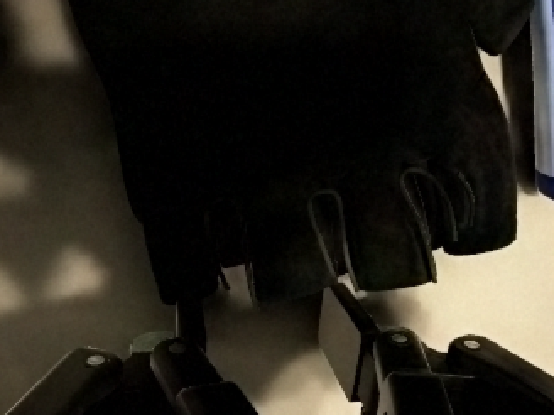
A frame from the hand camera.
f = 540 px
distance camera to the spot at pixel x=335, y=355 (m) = 0.156
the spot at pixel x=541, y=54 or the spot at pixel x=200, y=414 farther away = spot at pixel x=541, y=54
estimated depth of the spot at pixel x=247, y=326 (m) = 0.171
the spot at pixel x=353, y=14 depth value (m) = 0.130
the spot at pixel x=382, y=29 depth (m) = 0.133
